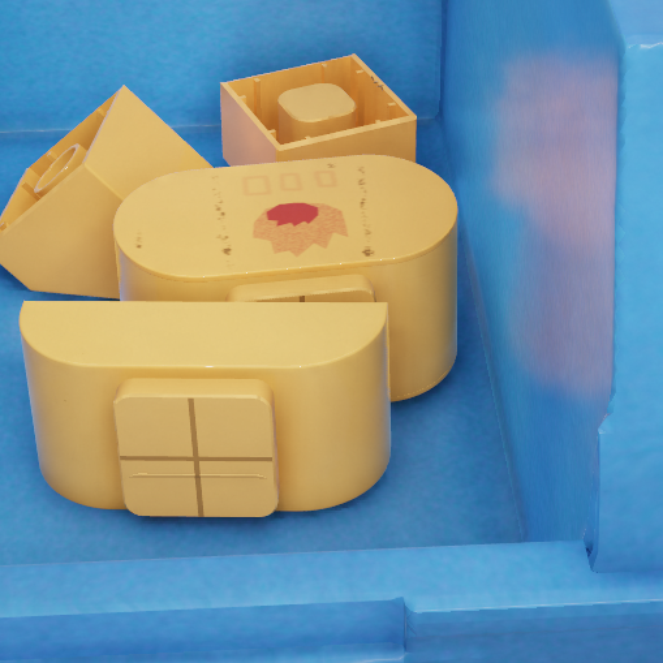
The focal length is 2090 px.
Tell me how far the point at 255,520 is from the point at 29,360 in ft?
0.158

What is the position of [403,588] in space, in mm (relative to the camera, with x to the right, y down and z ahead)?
(10, 34, 281)

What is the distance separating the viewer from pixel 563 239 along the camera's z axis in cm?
31.4

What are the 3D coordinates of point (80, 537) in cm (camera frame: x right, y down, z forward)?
(-4.3, 3.6, 36.4)

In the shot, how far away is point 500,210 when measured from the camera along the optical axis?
383 mm

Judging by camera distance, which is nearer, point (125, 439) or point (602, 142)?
point (602, 142)

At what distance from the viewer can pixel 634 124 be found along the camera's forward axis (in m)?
0.268

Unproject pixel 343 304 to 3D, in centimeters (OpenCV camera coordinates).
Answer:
(0.2, -0.5, 36.2)

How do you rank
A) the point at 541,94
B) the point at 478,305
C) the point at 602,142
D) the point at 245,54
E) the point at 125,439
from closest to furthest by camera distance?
the point at 602,142 → the point at 541,94 → the point at 125,439 → the point at 478,305 → the point at 245,54

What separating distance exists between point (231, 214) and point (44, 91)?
102mm

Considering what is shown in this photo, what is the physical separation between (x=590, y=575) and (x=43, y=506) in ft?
0.403

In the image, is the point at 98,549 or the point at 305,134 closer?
the point at 98,549

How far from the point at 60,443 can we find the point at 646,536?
0.121 metres

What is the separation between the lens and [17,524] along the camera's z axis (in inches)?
14.44

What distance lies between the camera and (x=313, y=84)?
0.457m

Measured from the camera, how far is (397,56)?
472mm

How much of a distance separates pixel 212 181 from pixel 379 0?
0.087 metres

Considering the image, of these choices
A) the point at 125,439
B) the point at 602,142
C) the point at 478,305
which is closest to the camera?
the point at 602,142

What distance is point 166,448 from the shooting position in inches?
13.93

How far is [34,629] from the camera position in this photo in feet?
0.917

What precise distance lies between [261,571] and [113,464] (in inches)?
3.31

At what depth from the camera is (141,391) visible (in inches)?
13.72
